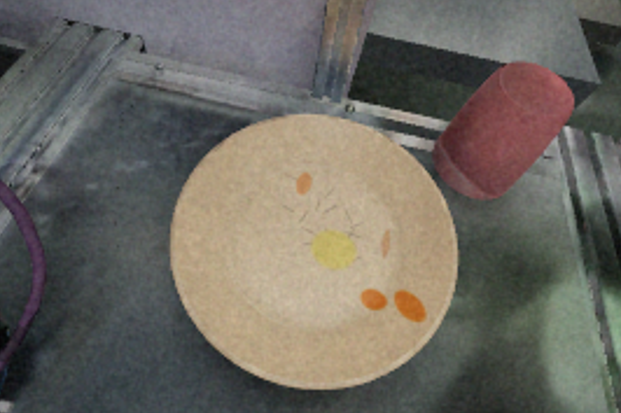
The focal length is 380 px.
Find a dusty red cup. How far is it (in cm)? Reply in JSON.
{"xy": [470, 150], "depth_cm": 30.0}
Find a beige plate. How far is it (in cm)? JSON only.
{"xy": [323, 283], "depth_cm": 27.1}
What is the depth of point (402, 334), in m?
0.24
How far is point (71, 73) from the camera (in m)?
0.36
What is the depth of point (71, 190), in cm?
29.4
